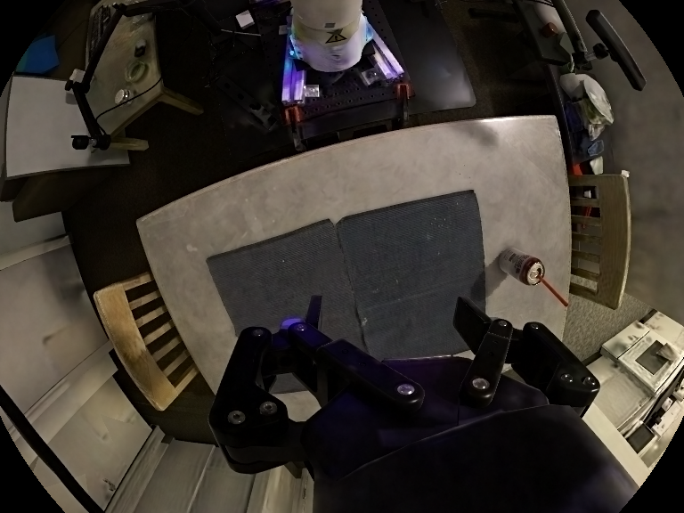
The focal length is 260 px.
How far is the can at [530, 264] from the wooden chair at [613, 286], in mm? About 433mm.
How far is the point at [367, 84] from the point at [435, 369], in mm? About 579mm.
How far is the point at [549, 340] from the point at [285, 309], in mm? About 580mm.
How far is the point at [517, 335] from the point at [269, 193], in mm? About 532mm.
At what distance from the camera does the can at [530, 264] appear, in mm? About 457mm.
